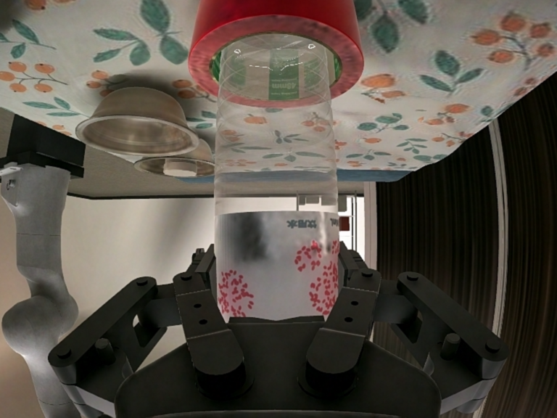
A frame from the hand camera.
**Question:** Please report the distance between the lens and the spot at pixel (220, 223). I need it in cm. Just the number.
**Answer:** 13.0

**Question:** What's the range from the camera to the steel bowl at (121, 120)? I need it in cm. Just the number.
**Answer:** 29.5

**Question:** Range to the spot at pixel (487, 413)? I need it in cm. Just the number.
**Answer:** 47.0

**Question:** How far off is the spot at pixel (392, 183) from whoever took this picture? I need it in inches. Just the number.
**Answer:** 45.8

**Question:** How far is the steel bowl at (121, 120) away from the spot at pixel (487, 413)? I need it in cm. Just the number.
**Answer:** 98.3

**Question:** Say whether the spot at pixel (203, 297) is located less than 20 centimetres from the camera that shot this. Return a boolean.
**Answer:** True

